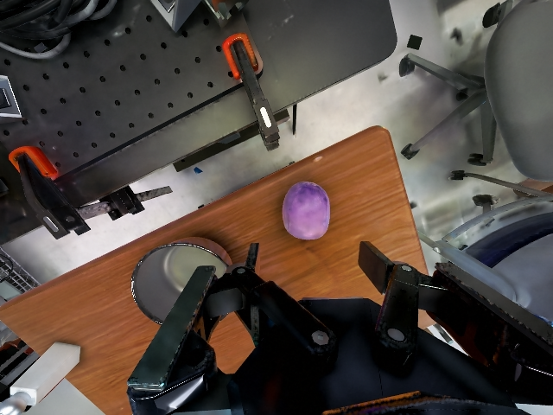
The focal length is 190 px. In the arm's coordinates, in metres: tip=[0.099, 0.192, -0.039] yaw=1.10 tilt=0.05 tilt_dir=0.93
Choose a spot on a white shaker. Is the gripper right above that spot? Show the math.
White shaker: pixel (65, 360)
Where the gripper would land: (298, 228)
Error right in the image ≈ -0.324 m
Error up in the image ≈ -0.201 m
Image right, in the arm's axes = (cos(yaw), sin(yaw)) = (cos(1.10), sin(1.10)) = (0.454, 0.891)
Image up, in the arm's axes = (-sin(yaw), cos(yaw)) = (-0.891, 0.454)
Move = error right × image right + error up × image up = -0.324 × (0.454, 0.891) + (-0.201) × (-0.891, 0.454) = (0.032, -0.380) m
New position = tip + move = (0.099, 0.192) + (0.032, -0.380) = (0.131, -0.188) m
Length of the move = √(0.032² + (-0.380)²) = 0.381 m
Lined up (within 0.02 m)? 0.381 ≥ 0.02, so no
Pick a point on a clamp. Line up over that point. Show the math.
Clamp: pixel (37, 176)
Where the gripper would land: (298, 228)
Error right in the image ≈ -0.288 m
Error up in the image ≈ 0.055 m
Image right, in the arm's axes = (cos(yaw), sin(yaw)) = (cos(1.10), sin(1.10)) = (0.454, 0.891)
Image up, in the arm's axes = (-sin(yaw), cos(yaw)) = (-0.891, 0.454)
Move = error right × image right + error up × image up = -0.288 × (0.454, 0.891) + 0.055 × (-0.891, 0.454) = (-0.180, -0.232) m
New position = tip + move = (0.099, 0.192) + (-0.180, -0.232) = (-0.081, -0.040) m
Length of the move = √((-0.180)² + (-0.232)²) = 0.294 m
Lined up before the move (within 0.02 m)? 0.294 ≥ 0.02, so no
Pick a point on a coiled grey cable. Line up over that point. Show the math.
Coiled grey cable: pixel (85, 15)
Where the gripper would land: (298, 228)
Error right in the image ≈ -0.194 m
Error up in the image ≈ 0.200 m
Image right, in the arm's axes = (cos(yaw), sin(yaw)) = (cos(1.10), sin(1.10)) = (0.454, 0.891)
Image up, in the arm's axes = (-sin(yaw), cos(yaw)) = (-0.891, 0.454)
Move = error right × image right + error up × image up = -0.194 × (0.454, 0.891) + 0.200 × (-0.891, 0.454) = (-0.266, -0.082) m
New position = tip + move = (0.099, 0.192) + (-0.266, -0.082) = (-0.167, 0.110) m
Length of the move = √((-0.266)² + (-0.082)²) = 0.278 m
Lined up before the move (within 0.02 m)? 0.278 ≥ 0.02, so no
